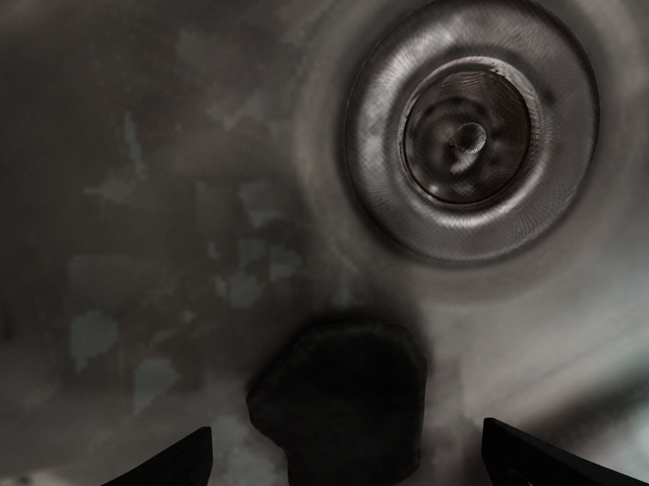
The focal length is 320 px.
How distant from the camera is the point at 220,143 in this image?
0.11 meters

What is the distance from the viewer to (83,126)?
4.24 inches

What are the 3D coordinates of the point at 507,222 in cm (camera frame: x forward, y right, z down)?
(12.5, 7.1, -0.8)

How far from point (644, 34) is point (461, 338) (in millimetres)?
123

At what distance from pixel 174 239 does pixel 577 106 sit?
15.2 cm

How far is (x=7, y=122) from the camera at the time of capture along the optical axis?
4.18 inches

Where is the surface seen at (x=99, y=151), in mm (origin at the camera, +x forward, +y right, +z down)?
(110, -76, -31)

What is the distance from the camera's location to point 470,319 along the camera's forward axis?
0.425 feet

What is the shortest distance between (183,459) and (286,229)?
7.4 centimetres

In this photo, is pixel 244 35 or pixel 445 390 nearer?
pixel 244 35

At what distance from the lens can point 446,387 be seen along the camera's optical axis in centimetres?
13.4

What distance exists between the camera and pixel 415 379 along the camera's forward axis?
0.394 feet

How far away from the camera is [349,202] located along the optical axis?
0.12m

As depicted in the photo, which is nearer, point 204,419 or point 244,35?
point 244,35

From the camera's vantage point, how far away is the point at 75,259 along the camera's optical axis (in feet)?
0.39

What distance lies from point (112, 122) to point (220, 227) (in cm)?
4.8

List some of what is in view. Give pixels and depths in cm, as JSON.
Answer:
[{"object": "sink drain strainer", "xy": [487, 149], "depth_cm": 13.4}]
